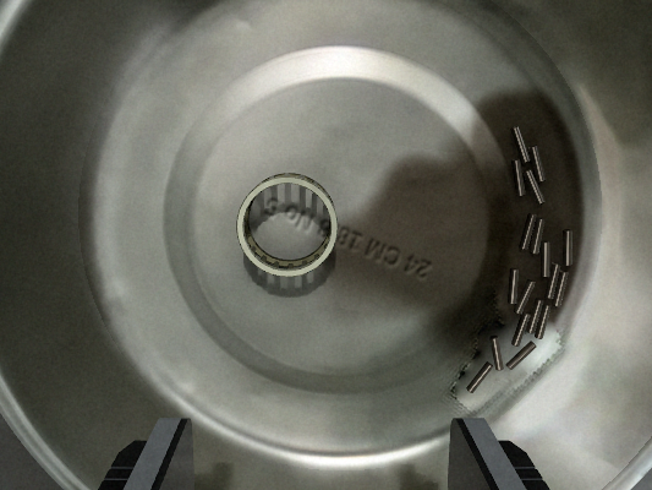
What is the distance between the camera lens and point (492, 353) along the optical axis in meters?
0.237

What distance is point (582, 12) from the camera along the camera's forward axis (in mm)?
194

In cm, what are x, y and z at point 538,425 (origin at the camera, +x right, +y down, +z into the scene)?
(7.6, 6.5, 22.6)

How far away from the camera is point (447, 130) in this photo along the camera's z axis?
0.217 metres

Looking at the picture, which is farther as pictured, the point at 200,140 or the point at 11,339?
the point at 200,140

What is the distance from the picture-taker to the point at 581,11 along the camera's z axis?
0.637 ft

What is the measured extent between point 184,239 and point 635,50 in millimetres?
158

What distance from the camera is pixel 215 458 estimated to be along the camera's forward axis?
0.757 ft

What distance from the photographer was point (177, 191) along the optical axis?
8.73 inches

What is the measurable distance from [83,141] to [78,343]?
7.0 cm

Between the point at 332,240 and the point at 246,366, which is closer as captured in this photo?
the point at 332,240

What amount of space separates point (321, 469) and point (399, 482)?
0.030 m

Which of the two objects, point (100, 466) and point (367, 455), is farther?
point (367, 455)

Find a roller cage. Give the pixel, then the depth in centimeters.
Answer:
(285, 177), 20.1 centimeters

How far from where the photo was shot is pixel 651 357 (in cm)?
20.5

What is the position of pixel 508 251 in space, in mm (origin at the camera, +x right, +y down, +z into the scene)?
(66, 2, 229)

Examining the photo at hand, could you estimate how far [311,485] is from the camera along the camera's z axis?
234 mm

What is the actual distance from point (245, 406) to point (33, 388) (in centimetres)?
7.7
